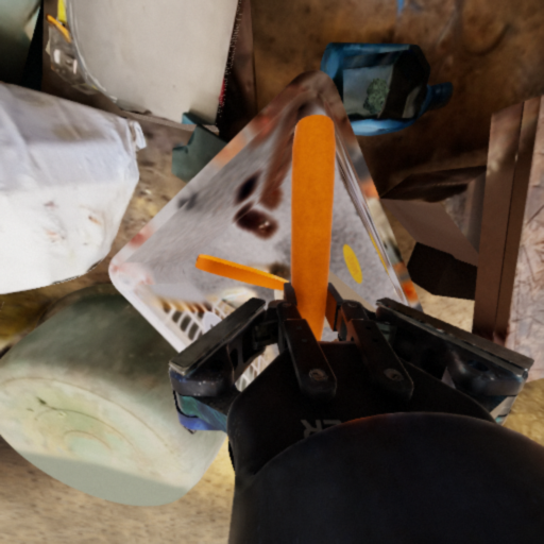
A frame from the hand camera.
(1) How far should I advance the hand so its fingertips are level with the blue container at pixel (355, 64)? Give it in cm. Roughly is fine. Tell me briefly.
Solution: Something like 26 centimetres.
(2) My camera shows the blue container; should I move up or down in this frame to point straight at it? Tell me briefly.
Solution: Looks like up.
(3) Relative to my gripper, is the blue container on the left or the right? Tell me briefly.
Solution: Hmm, right.
